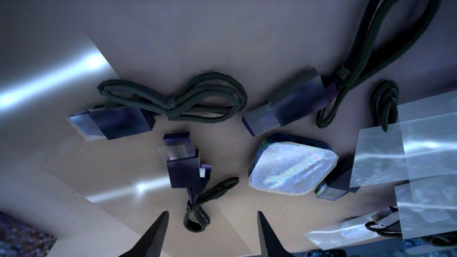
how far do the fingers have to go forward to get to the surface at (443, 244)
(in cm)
About 1.3 cm, forward only.
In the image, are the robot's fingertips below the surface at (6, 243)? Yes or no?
No.
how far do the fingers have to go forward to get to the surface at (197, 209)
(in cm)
About 1.2 cm, forward only.
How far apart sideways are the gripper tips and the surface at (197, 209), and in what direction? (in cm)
I'd say 1.2 cm left.
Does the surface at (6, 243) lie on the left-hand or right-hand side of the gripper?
The answer is left.
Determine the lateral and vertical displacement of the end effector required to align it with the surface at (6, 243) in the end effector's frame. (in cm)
It's 15.1 cm left and 4.0 cm down in the gripper's frame.
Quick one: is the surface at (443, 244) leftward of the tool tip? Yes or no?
No.
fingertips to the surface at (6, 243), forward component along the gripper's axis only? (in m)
About 0.010 m.
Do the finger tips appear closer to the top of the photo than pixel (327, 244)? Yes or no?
Yes.
